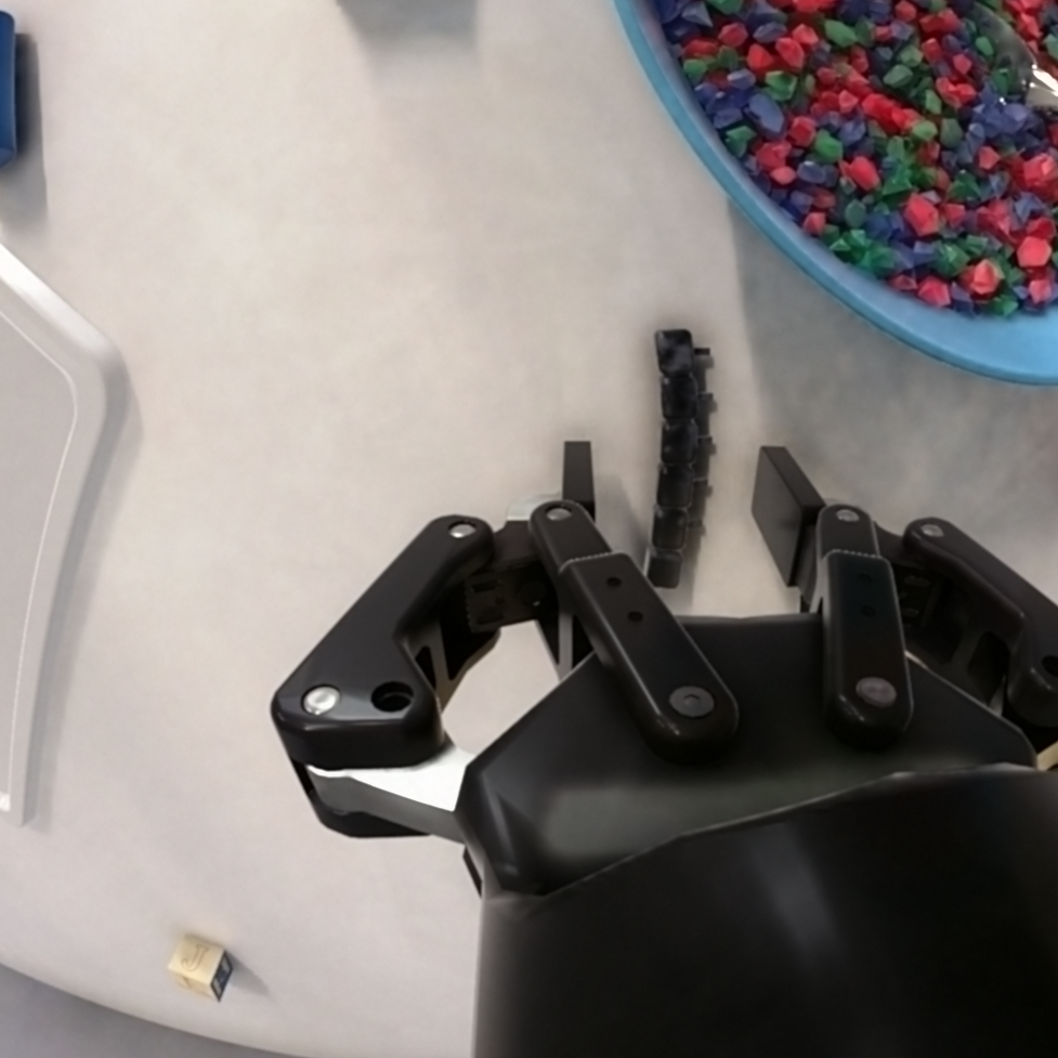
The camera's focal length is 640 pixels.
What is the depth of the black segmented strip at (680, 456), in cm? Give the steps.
True size ≈ 7.4 cm
Endpoints: (675, 588), (685, 328)
Size in the image = √((685 − 675)² + (588 − 328)²) = 260 px
Depth = focal length × true size ÷ size in the image = 640 × 7.4 ÷ 260 = 18.2 cm
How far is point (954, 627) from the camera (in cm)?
11.9
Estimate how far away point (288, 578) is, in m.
0.195
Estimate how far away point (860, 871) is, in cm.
3.4
